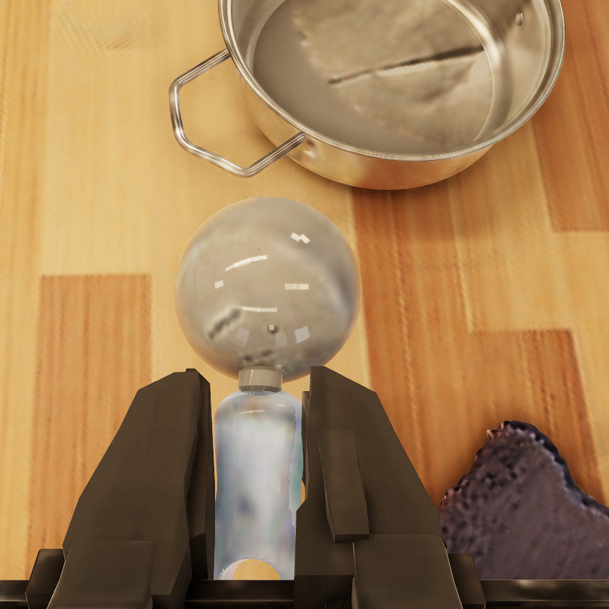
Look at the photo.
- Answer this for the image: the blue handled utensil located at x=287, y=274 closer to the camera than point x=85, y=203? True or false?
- true
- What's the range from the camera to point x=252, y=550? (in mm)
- 134mm
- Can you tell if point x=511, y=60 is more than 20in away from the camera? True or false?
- false
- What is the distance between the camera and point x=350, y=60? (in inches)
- 10.1in
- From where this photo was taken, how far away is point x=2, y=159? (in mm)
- 231mm
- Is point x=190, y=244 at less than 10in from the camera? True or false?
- true
